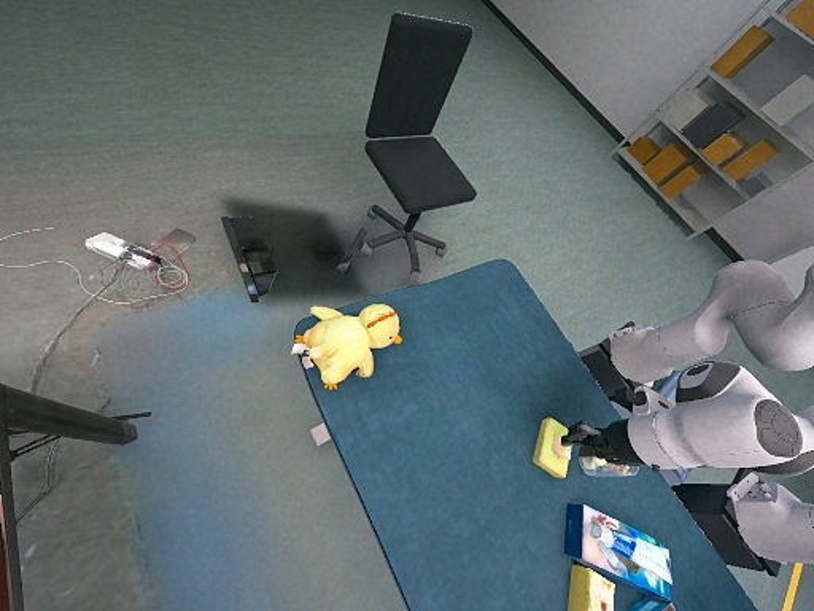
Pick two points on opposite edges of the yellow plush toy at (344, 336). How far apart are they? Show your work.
Actual span ≈ 17.9 cm
Edge pixels: (316, 365), (378, 303)
Apparent span = √((378 - 316)² + (365 - 303)²) = 88 px
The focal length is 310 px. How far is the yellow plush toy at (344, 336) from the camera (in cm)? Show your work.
Depth = focal length × actual span / apparent span = 310 × 17.9 / 88 = 63.1 cm
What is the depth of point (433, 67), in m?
1.327
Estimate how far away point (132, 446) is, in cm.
107.0
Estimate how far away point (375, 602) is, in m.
1.090
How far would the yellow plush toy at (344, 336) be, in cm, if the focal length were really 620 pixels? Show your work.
Depth = focal length × actual span / apparent span = 620 × 17.9 / 88 = 126.1 cm
